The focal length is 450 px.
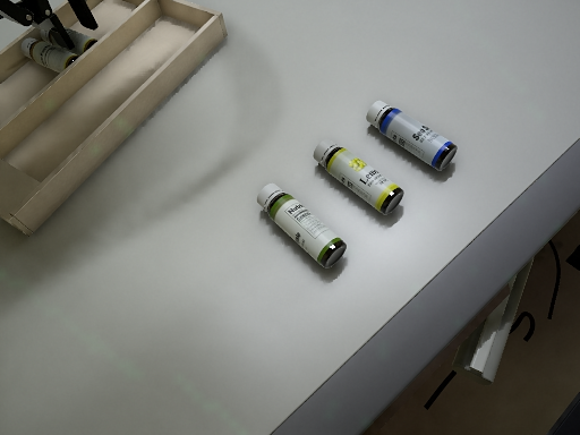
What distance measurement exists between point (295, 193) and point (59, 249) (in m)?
0.20

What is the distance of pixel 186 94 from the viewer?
43.8 centimetres

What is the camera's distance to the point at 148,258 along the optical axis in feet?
1.14

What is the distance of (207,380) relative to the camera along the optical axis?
29.6 cm

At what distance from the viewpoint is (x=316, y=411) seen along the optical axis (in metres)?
0.28

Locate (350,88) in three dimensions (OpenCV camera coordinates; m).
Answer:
(0.057, -0.120, 0.420)

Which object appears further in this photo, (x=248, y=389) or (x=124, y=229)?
(x=124, y=229)

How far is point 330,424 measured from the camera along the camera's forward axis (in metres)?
0.28

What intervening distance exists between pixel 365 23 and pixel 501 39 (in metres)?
0.13

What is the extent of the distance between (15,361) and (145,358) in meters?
0.10

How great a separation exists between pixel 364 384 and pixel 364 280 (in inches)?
2.77

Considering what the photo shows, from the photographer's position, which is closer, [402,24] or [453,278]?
[453,278]

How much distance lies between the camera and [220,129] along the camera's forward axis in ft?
1.34

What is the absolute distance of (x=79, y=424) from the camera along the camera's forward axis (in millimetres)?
289

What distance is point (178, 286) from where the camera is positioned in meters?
0.33

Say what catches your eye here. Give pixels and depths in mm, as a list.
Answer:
- white bottle (367, 176): 338 mm

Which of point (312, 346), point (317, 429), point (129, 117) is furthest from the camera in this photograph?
point (129, 117)

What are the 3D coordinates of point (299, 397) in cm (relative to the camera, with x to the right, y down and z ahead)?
(0.6, 11.4, 28.5)
